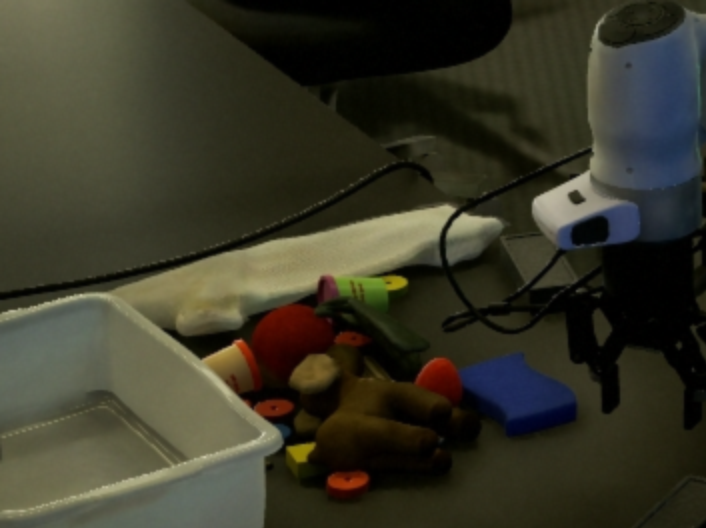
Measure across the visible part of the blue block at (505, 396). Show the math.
Physical size ≈ 8.3 cm
Opposite edges: (470, 406), (561, 383)
Apparent size = √((561 - 470)² + (406 - 383)²) = 94 px
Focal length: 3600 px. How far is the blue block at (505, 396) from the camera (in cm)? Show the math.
Distance from the camera = focal length · physical size / apparent size = 3600 · 8.3 / 94 = 317.9 cm
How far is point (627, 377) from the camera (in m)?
3.219
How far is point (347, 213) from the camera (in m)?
3.574
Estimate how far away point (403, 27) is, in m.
4.843
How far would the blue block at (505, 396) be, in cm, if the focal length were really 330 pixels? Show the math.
Distance from the camera = focal length · physical size / apparent size = 330 · 8.3 / 94 = 29.1 cm
